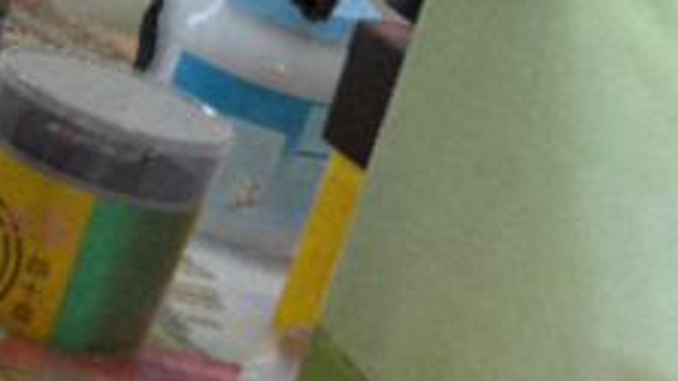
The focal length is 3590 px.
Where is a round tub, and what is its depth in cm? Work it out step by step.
Pixel: (113, 255)
Edge pixels: (31, 338), (105, 133)
Size in the image = sqrt((105 - 31)^2 + (338 - 133)^2) = 218 px
True size: about 12.3 cm
Depth = focal length * true size / size in the image = 3590 * 12.3 / 218 = 202.6 cm
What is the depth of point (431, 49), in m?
1.483
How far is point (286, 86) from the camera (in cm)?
224.3
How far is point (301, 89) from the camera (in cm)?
224.7
